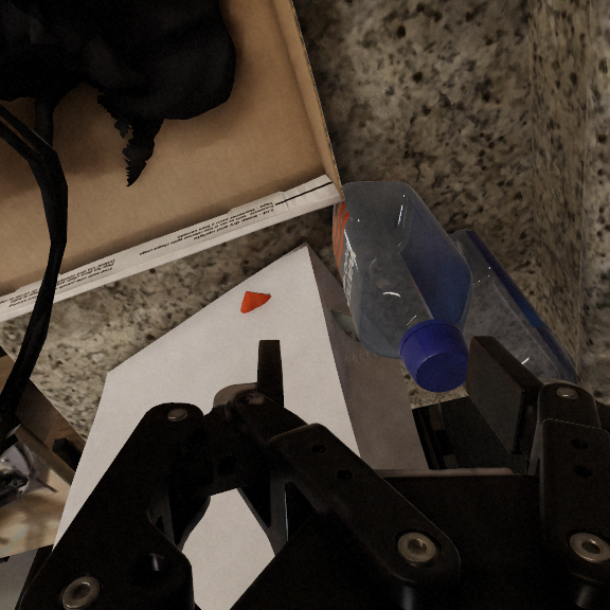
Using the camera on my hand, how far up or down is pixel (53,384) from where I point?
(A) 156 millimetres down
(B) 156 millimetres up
A
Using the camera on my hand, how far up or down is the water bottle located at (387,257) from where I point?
14 millimetres up
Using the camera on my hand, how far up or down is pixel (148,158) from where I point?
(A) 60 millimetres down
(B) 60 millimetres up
B
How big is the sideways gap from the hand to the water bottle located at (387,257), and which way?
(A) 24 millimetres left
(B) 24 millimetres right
B
